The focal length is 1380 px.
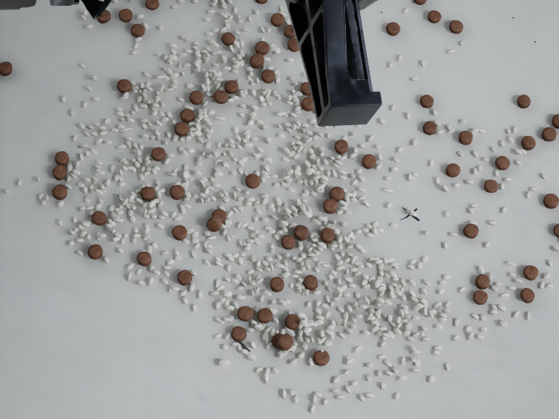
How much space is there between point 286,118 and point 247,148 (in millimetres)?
28

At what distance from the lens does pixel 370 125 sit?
27.79 inches

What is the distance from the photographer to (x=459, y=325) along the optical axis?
656 millimetres

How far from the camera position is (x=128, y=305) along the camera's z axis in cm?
65.3

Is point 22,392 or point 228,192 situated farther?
point 228,192

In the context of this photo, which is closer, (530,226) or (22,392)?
(22,392)

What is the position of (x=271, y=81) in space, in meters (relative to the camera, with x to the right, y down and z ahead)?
(-0.004, -0.066, 0.714)

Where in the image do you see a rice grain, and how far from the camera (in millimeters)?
(408,326), 651 millimeters

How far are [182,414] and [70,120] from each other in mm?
167

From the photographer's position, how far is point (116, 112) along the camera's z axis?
2.300 feet

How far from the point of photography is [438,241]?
2.218 feet

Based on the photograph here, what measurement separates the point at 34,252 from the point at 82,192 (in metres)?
0.039

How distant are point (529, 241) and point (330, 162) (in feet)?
0.348

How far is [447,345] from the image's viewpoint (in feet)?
2.134

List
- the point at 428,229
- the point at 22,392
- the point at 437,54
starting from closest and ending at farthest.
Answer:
the point at 22,392 < the point at 428,229 < the point at 437,54

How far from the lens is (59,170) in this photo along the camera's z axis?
26.83 inches

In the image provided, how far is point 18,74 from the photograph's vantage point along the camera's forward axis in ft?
2.335

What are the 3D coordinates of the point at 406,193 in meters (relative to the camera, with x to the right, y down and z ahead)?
(0.063, -0.008, 0.688)
